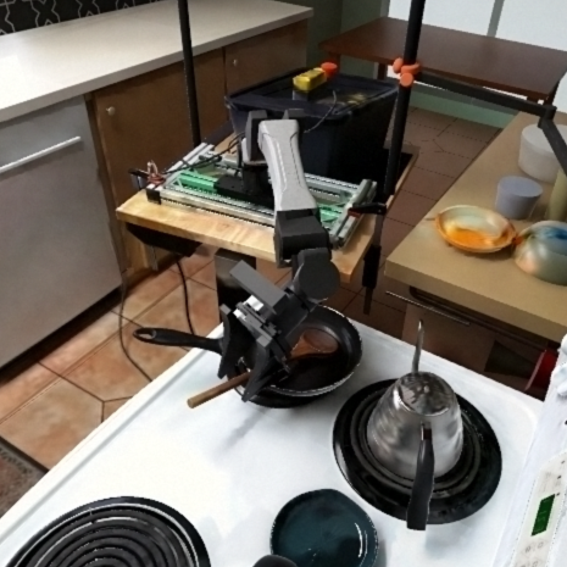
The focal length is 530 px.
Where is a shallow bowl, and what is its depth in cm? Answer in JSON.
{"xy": [457, 227], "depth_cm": 125.3}
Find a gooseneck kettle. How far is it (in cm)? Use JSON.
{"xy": [415, 457], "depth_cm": 70.5}
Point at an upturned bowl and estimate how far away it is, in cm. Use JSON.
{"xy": [555, 250], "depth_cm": 110.0}
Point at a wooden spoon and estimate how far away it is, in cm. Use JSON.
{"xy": [317, 343], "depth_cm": 90.6}
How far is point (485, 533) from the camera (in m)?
0.69
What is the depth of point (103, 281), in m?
2.16
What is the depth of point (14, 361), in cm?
193.2
